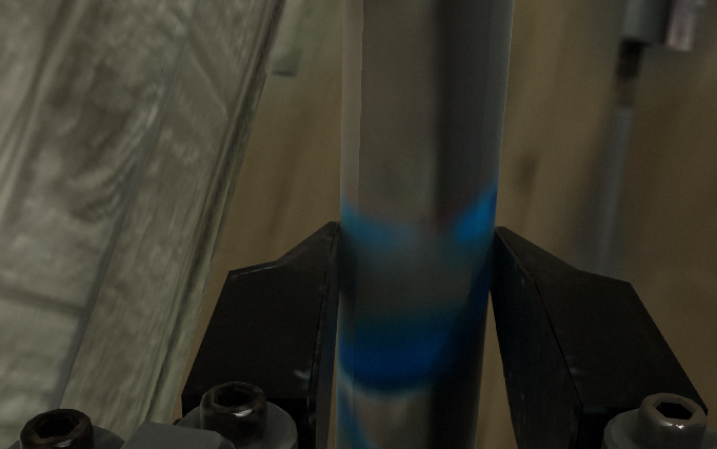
Depth reading at the point at column 353, row 385?

13.1 cm

For the point at column 416, row 358 and the point at column 542, row 422, which is farther from the camera?

The point at column 416, row 358

I'm wondering how far the point at column 353, row 385 is from the point at column 390, row 262.

2.2 cm

Compare the point at column 512, row 236 with the point at column 616, row 391: which one is closer to the camera?

The point at column 616, row 391

The point at column 484, row 72 is how far from the camera?

11.2 cm

